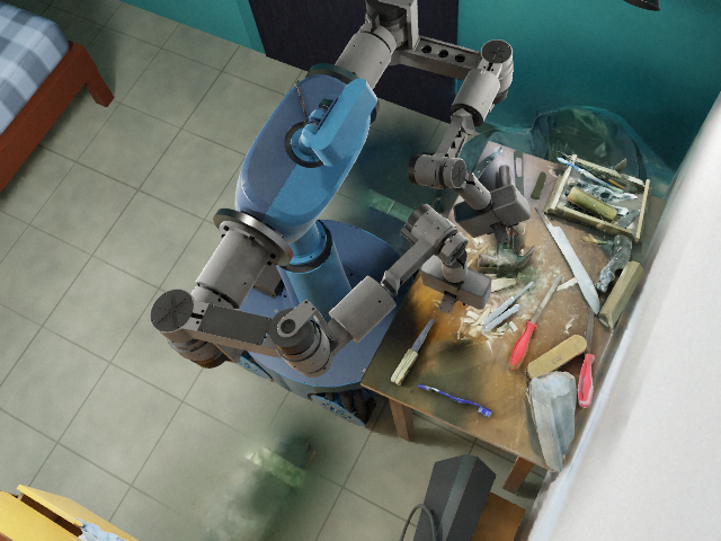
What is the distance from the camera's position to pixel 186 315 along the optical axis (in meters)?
1.257

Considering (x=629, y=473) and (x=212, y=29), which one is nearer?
(x=629, y=473)

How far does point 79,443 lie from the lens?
2413mm

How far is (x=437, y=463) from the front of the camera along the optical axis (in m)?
1.906

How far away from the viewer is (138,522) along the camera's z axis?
7.522 ft

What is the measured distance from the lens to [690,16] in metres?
1.856

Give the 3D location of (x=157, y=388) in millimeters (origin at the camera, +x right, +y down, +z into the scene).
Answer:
(-673, 390, 2464)

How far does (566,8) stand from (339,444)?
56.55 inches

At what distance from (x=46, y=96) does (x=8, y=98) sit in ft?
0.509

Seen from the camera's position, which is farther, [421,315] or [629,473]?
[421,315]

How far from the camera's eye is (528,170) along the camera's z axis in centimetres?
183.6

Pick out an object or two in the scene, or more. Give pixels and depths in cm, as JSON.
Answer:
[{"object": "wooden tool crate", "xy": [580, 214], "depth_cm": 173.6}, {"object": "wooden block", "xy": [613, 309], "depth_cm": 163.8}, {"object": "dark grey long box", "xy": [463, 503], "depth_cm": 180.6}, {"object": "red handled file", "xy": [517, 361], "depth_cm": 162.3}]

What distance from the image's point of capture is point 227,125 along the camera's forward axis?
9.414 feet

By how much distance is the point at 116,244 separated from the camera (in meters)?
2.704

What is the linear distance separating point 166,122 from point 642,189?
1.864m

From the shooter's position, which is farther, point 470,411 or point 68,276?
point 68,276

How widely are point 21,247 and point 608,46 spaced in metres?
2.117

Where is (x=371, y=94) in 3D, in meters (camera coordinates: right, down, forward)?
(0.018, -0.295, 1.244)
